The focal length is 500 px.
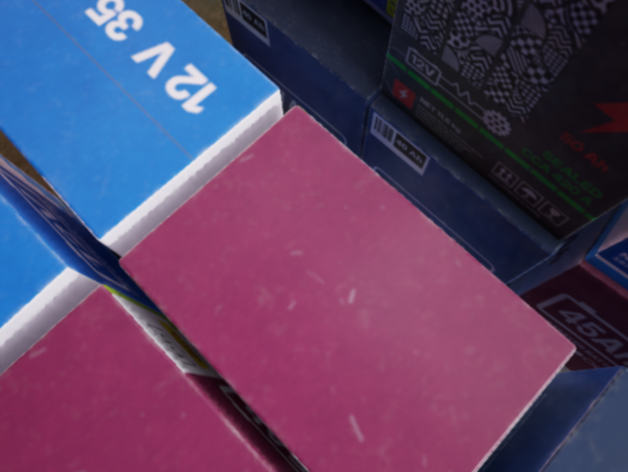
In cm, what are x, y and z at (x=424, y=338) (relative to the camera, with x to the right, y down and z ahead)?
(5.5, 5.1, 25.1)

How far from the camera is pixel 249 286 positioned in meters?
0.260

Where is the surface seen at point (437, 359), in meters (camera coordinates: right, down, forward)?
(0.061, 0.061, 0.247)

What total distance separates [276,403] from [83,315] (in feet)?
0.355

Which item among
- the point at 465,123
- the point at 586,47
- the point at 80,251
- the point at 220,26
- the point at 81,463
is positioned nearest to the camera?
the point at 81,463

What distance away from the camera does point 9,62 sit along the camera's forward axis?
305 mm

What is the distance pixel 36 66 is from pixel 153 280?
15.6 centimetres

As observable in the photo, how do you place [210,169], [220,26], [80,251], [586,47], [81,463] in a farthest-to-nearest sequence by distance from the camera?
[220,26], [80,251], [210,169], [586,47], [81,463]

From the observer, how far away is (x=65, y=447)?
0.238m

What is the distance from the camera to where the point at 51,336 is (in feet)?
0.833

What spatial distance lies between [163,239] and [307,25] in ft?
0.937

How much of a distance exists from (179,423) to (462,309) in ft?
0.490

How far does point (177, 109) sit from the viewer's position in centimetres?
29.3

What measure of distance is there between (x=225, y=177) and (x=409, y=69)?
18.9 cm

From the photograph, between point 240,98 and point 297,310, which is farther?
point 240,98

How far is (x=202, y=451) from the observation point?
0.236m

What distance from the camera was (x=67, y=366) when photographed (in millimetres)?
249

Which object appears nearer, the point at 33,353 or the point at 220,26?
the point at 33,353

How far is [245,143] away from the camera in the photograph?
1.023 feet

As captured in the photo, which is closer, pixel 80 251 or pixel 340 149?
pixel 340 149

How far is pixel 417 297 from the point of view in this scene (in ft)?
0.843

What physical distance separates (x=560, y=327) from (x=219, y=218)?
39.2cm

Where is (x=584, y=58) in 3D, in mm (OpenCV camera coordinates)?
(142, -93, 263)
